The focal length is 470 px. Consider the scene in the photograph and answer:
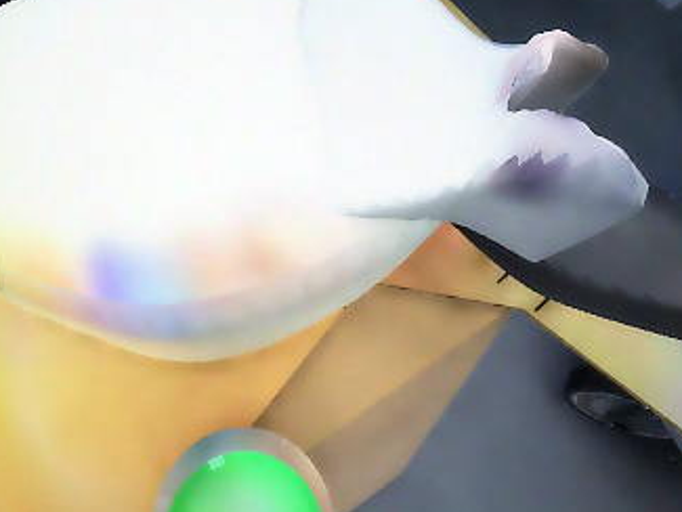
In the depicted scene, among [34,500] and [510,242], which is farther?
[34,500]

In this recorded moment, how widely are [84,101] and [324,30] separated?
8.3cm

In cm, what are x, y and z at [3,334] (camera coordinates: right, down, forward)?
(-20.5, 4.8, 24.5)

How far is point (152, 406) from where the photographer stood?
251 mm

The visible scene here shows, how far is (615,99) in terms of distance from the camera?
4.071 feet

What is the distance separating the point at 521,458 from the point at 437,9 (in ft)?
2.88

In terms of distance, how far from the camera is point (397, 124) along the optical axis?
0.495 ft

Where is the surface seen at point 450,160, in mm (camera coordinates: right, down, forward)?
(29, -27, 148)

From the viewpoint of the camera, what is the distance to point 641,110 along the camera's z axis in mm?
1242

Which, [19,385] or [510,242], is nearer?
[510,242]

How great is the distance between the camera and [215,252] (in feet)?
0.48

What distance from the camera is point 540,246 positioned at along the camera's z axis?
0.545 feet

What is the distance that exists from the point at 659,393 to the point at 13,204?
1.195 ft

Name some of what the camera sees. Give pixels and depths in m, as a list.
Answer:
- white plastic bag [160, 150]: 0.147 m

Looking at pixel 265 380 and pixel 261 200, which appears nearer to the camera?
pixel 261 200

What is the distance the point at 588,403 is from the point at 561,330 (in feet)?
2.22

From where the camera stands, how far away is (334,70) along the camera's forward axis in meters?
0.15

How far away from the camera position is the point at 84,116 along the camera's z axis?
14.5 centimetres
